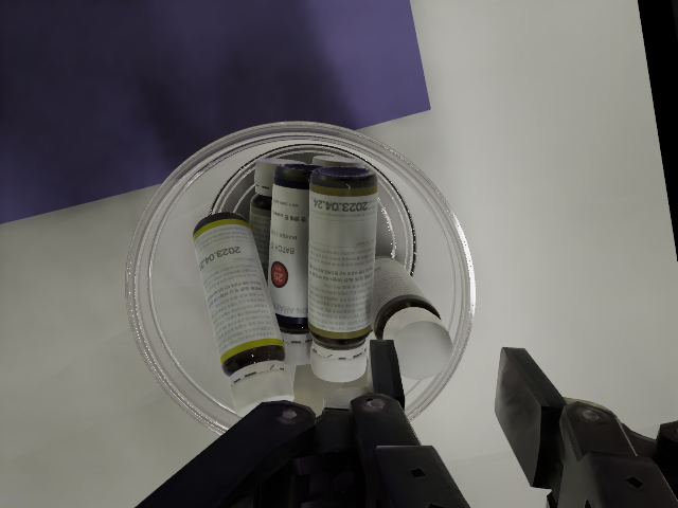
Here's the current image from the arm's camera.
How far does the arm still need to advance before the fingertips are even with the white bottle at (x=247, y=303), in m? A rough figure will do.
0.04
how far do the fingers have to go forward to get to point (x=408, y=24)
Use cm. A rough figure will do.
9
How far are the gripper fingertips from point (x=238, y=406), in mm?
73
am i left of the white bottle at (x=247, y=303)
Nope.
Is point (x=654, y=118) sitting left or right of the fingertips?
right
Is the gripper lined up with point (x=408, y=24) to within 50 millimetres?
Nope.
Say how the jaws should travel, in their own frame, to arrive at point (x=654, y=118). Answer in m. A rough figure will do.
0.10 right, then 0.07 up, then 0.10 forward
